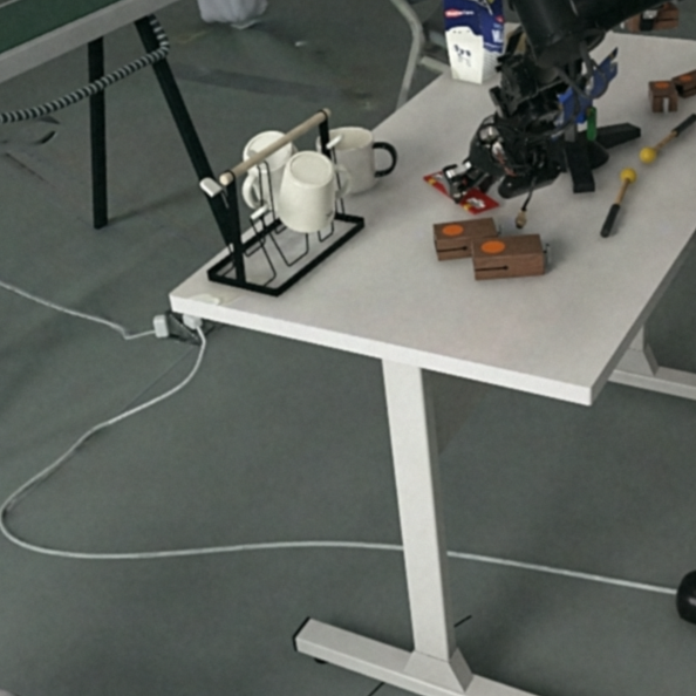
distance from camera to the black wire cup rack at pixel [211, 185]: 1.7 m
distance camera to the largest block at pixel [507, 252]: 1.7 m
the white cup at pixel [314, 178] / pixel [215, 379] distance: 1.3 m
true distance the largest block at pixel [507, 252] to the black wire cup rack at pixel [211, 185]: 0.4 m
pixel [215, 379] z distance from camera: 2.9 m
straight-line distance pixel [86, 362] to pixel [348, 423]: 0.7 m
